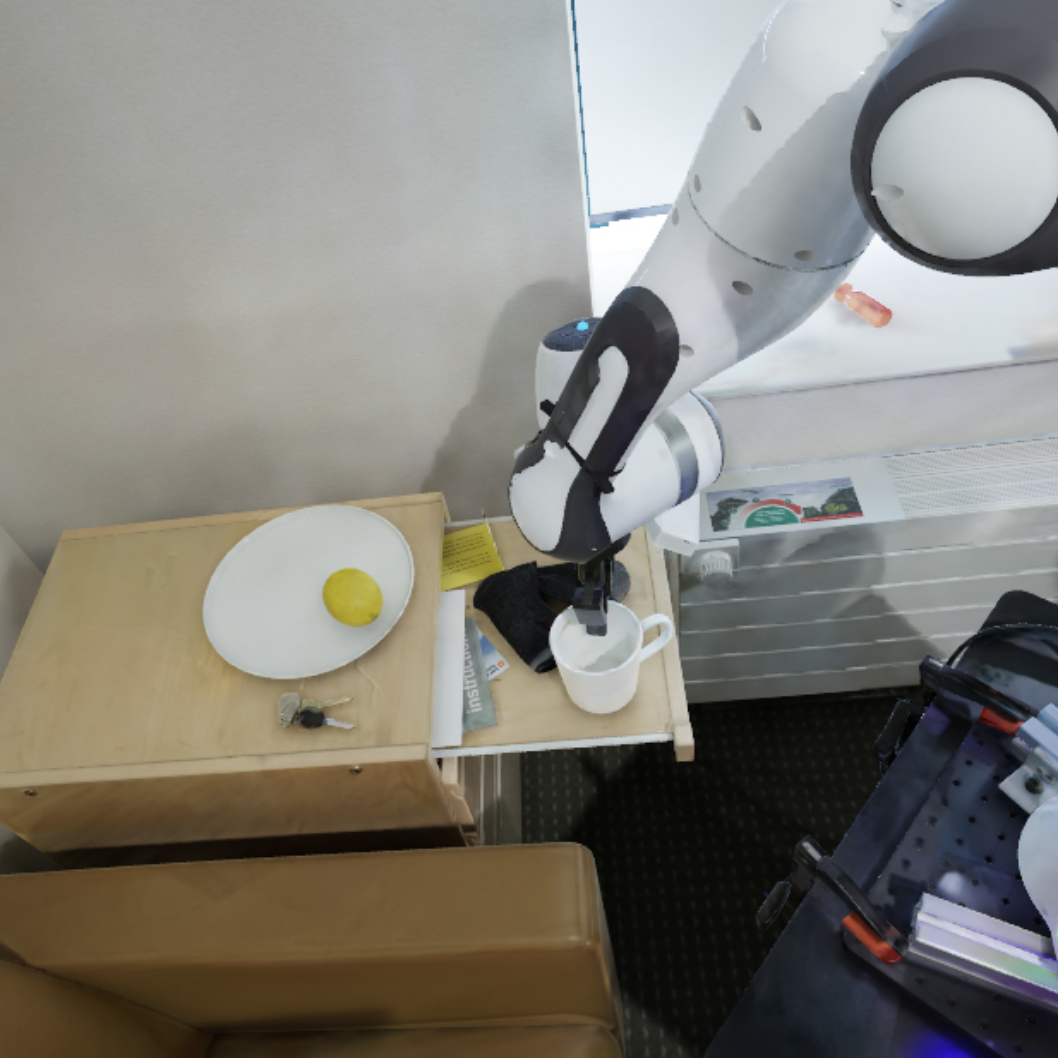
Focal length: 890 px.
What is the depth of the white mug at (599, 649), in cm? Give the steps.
Real size ≈ 11.4 cm
Edges: (569, 695), (627, 607)
Size in the image = √((627 − 569)² + (695 − 607)²) = 105 px
Depth = focal length × real size ÷ size in the image = 890 × 11.4 ÷ 105 = 96.6 cm
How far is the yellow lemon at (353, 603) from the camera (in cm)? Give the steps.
Real size ≈ 7.0 cm
Edges: (353, 567), (353, 627)
Size in the image = 627 − 567 = 60 px
Depth = focal length × real size ÷ size in the image = 890 × 7.0 ÷ 60 = 103.8 cm
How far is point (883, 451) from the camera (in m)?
1.28
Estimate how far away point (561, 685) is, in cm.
101.7
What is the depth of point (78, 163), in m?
0.95
